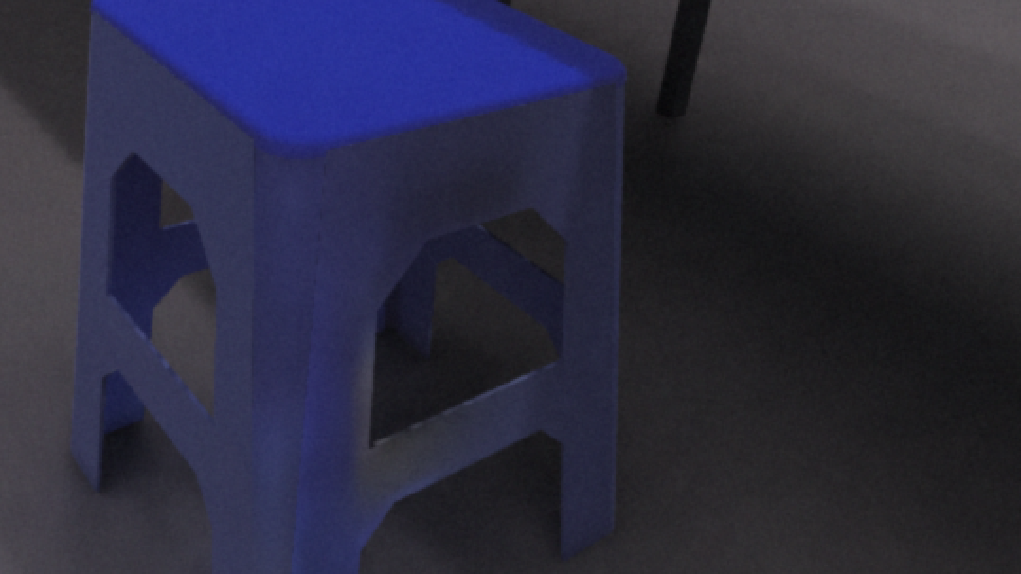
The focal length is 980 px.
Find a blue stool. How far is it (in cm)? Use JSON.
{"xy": [343, 199], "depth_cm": 57.9}
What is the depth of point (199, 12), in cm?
70.3
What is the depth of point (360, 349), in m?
0.64
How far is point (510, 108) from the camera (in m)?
0.64
